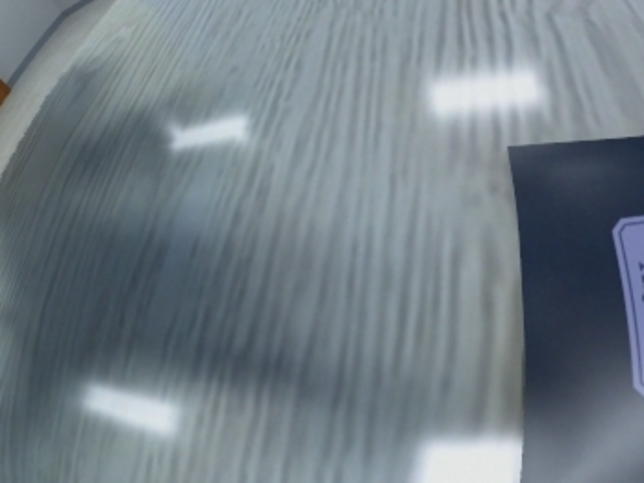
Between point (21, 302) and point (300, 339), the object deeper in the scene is point (21, 302).
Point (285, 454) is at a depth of 0.07 m.
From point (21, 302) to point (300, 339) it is 0.12 m.
